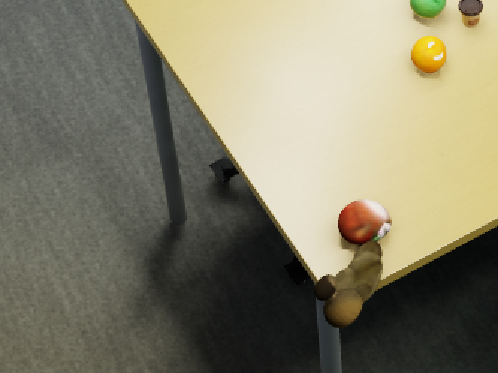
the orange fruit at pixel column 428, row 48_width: 0.07 metres
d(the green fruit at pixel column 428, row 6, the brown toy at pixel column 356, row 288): 0.69 metres
